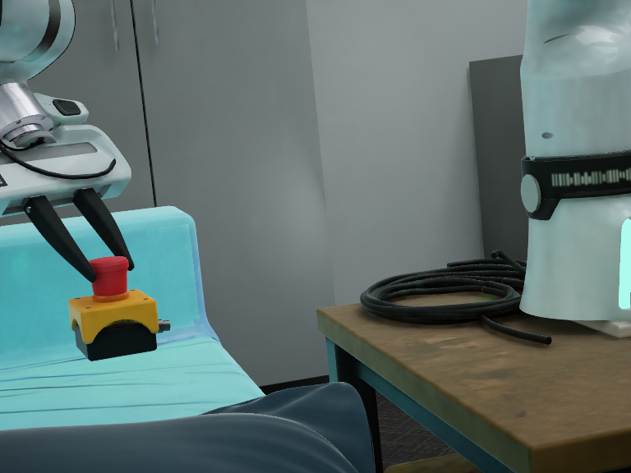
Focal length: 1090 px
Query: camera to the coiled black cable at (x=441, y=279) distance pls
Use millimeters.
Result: 1184
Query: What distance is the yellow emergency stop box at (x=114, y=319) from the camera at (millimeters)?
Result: 1059
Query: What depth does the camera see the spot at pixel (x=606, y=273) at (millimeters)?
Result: 923
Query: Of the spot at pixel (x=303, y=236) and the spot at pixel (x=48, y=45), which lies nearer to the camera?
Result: spot at pixel (x=48, y=45)
